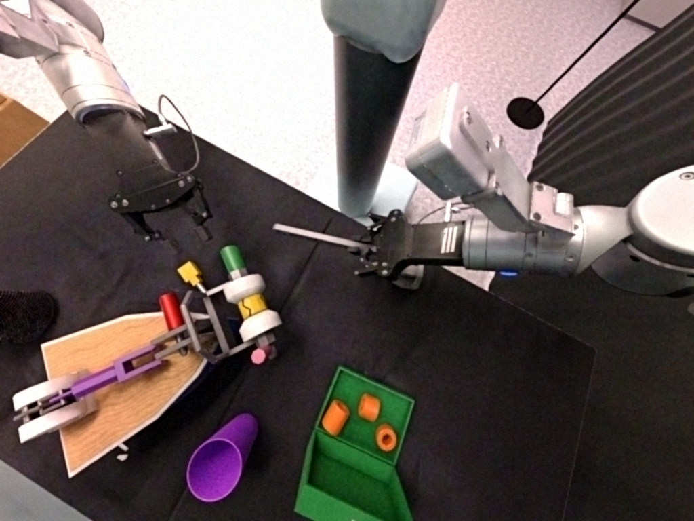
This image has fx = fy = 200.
nearer of the orange hollow cylinder @ (x=332, y=417) and the key pin @ (x=192, y=271)	the orange hollow cylinder
d(the purple cup @ (x=218, y=473), the white faceted disc @ (x=245, y=285))	25.5 cm
straight-line distance the black mesh pen holder @ (x=33, y=321) to the toy boat @ (x=127, y=353)	21.5 cm
the spindle @ (x=230, y=256) depth	27.4 cm
